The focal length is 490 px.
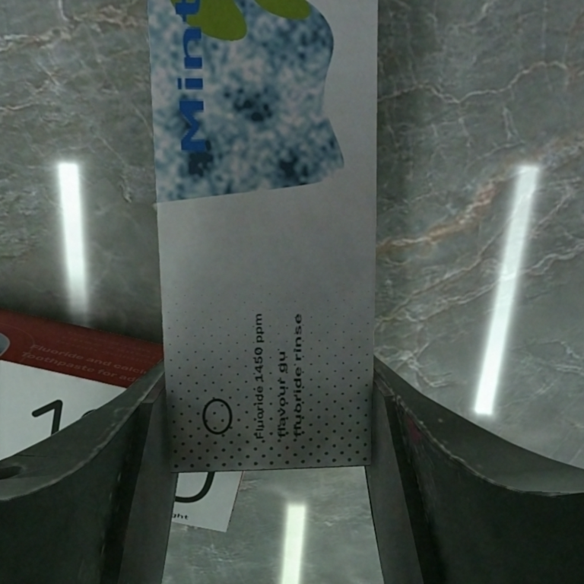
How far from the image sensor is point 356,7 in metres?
0.10

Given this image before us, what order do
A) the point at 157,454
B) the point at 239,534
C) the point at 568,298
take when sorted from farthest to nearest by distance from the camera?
the point at 239,534
the point at 568,298
the point at 157,454

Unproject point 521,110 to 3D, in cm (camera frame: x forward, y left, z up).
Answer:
(17.3, -8.1, 6.4)

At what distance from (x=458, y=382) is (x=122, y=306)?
0.14 meters

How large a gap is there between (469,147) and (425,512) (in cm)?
13.4

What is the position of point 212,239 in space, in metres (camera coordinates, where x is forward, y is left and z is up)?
(0.104, 0.017, 0.011)

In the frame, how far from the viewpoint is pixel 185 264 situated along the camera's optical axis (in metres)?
0.10

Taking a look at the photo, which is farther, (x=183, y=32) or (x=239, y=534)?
(x=239, y=534)

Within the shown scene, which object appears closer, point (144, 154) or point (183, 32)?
point (183, 32)

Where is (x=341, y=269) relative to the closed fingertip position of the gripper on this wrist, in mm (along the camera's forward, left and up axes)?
(-31, -17, 19)

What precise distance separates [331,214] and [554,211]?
11.9 centimetres

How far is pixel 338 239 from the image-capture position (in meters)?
0.11

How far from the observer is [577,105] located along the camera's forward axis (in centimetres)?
17.3

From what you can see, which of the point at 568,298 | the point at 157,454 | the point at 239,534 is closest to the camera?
the point at 157,454

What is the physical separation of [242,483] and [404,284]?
0.360ft

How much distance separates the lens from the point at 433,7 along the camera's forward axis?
0.538 ft

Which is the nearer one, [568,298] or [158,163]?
[158,163]

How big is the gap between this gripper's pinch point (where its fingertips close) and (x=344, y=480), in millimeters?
106

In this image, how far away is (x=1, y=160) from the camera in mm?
176

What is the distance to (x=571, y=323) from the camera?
7.67 inches

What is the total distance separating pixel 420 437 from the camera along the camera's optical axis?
0.276ft

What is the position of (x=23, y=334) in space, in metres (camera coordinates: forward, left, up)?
(0.173, 0.094, -0.015)

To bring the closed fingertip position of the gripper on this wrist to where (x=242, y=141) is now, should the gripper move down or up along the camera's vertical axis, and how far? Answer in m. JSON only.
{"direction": "up", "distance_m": 0.045}

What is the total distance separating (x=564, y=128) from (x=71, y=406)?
0.635 feet

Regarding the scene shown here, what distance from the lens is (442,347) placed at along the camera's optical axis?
19.7 centimetres

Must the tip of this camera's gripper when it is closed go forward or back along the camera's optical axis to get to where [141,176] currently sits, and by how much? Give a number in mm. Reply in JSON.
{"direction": "forward", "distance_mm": 40}
